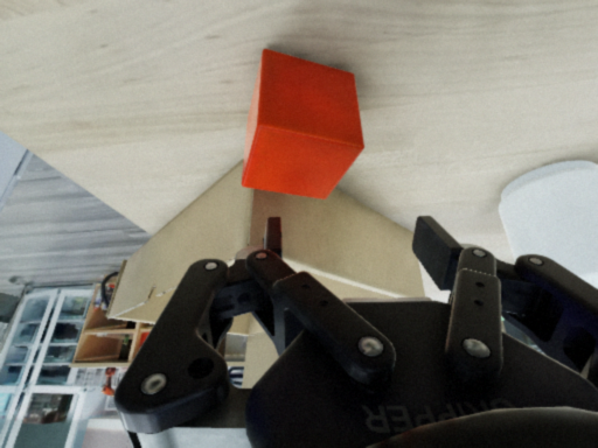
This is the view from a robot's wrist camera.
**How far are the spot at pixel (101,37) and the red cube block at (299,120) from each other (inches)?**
Around 4.3 in, point to point.

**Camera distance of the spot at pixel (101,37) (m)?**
It's about 0.151 m away.

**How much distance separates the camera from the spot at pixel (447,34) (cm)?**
I'd estimate 15.0 cm.

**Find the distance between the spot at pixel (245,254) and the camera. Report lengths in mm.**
Somewhere near 129 mm.

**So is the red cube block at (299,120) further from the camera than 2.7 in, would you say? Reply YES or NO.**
YES.

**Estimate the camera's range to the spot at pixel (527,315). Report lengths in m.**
I'd say 0.120 m.

